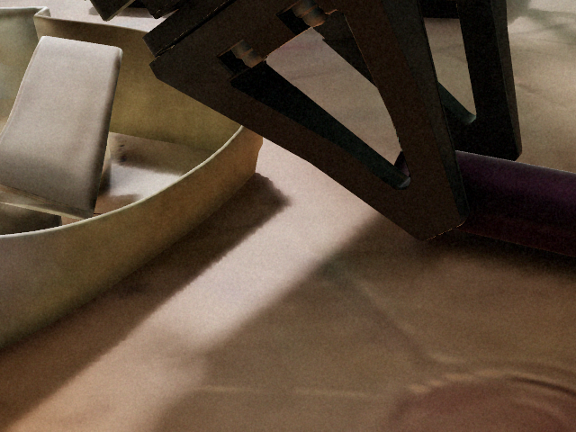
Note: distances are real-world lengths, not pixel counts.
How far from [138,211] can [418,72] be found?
7.7 cm

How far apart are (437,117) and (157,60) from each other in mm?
69

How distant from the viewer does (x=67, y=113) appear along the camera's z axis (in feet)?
1.001

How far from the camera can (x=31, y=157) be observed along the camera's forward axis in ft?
0.927

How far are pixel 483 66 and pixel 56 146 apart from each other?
0.370 feet

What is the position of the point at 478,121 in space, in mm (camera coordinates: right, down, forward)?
(51, -25, 305)

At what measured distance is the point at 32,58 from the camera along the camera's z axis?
12.83 inches

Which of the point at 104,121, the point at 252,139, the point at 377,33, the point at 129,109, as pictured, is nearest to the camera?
the point at 377,33

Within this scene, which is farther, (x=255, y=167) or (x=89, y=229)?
(x=255, y=167)

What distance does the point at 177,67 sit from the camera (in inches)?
10.78

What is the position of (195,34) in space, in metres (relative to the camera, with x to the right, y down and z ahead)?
(-0.022, -0.042, 0.265)

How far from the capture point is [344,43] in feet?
1.042

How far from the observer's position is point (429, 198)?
0.896 ft

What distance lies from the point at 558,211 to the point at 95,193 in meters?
0.112

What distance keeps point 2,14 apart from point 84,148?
0.388 feet

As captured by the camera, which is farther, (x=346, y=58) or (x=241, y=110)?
(x=346, y=58)

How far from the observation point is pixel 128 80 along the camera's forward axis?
36.5 cm

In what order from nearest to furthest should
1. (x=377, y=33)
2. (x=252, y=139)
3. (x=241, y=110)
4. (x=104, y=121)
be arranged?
(x=377, y=33) < (x=241, y=110) < (x=104, y=121) < (x=252, y=139)

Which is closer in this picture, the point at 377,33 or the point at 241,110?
the point at 377,33

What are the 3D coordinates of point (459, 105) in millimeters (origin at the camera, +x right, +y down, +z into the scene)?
(47, -30, 313)

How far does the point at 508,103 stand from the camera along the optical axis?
11.75 inches

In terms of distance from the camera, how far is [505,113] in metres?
0.300

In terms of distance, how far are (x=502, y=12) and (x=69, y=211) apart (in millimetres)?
123
